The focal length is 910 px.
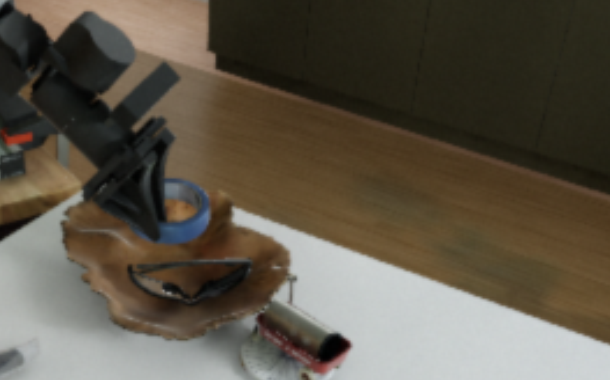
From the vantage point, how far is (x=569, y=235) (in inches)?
105.62

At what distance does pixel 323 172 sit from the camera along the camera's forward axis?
2.879m

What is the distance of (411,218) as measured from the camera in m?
2.684

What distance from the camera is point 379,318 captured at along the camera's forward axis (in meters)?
1.065

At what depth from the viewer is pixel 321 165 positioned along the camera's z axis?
2.917 meters

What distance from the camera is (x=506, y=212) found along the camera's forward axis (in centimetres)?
276.5

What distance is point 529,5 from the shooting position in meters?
2.741

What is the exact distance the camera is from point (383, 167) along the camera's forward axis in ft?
9.639

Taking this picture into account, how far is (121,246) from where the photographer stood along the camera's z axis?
1080 millimetres

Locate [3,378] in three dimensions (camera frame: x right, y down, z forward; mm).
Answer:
(-315, 198, 913)
